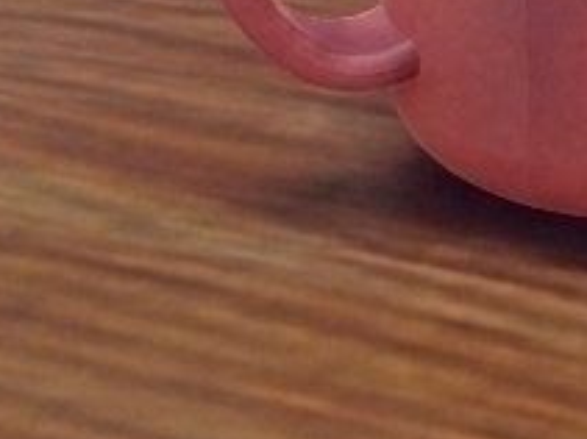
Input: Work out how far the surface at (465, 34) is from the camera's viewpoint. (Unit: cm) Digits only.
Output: 16.6
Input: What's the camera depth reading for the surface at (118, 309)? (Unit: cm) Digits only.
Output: 16.5
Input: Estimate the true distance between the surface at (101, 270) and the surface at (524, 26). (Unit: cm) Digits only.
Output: 4.8
